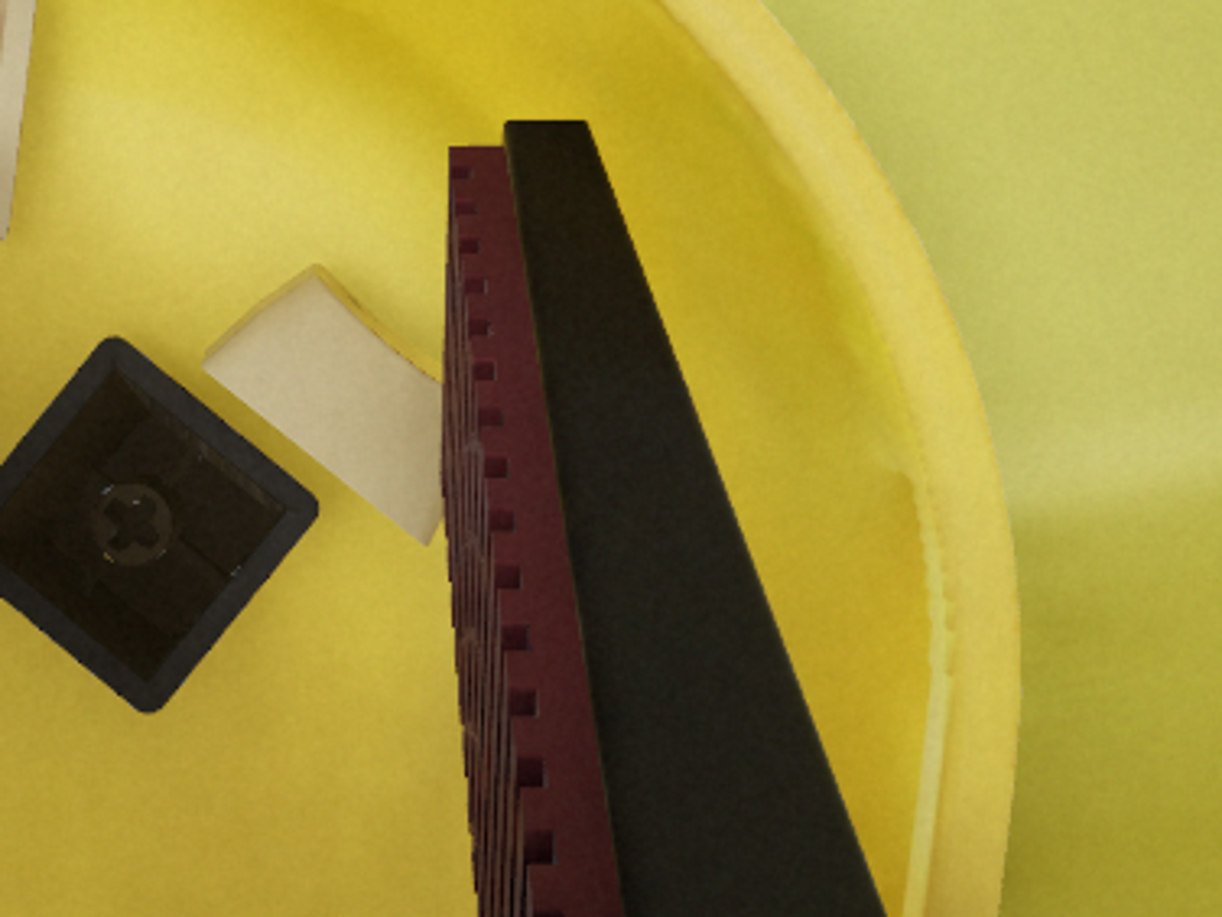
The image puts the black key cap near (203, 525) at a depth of 17.8 cm.
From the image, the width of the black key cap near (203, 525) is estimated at 1.8 cm.
